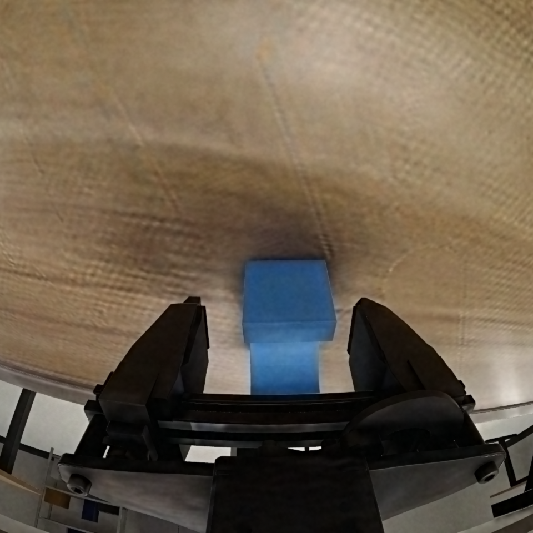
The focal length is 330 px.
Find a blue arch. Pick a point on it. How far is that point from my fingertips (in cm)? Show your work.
Where the fingertips would meet: at (279, 327), depth ≈ 11.5 cm
Blue arch: at (293, 287), depth ≈ 11.2 cm
Forward = object depth - fingertip depth = 11.2 - 11.5 = -0.3 cm
Right of the fingertips ≈ 0.5 cm
Down from the fingertips ≈ -1.4 cm
Straight-line distance = √(forward² + right² + down²) = √((-0.3)² + 0.5² + (-1.4)²) = 1.5 cm
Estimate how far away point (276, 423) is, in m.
0.070
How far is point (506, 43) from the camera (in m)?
0.066
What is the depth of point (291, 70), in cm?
7.8
